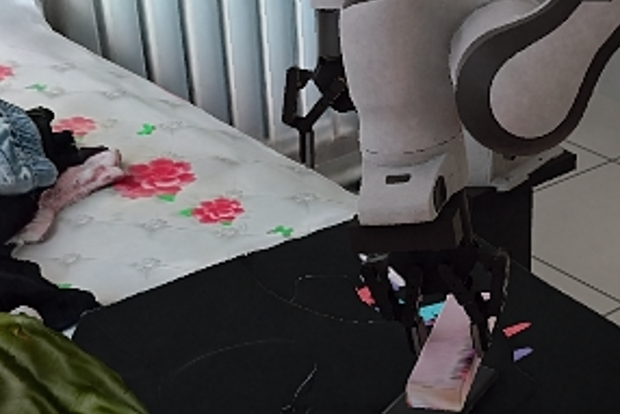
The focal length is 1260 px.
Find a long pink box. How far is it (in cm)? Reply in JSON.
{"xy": [449, 369], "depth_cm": 112.7}
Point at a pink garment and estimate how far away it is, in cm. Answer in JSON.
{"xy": [105, 167], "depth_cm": 181.4}
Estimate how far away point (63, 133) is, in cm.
193.2
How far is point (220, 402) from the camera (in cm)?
134.5
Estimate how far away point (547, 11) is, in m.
0.918
